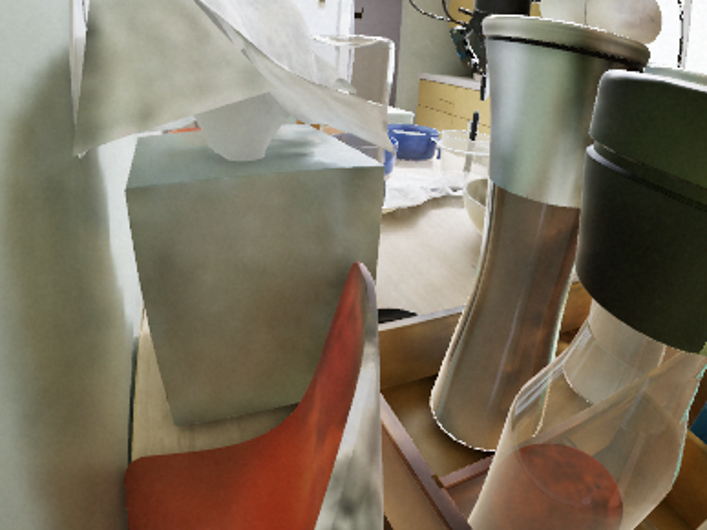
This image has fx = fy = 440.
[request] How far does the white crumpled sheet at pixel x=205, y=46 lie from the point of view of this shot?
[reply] Approx. 0.124 m
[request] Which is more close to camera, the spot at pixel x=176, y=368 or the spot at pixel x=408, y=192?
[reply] The spot at pixel x=176, y=368
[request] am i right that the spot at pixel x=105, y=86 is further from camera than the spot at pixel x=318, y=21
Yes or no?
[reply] No
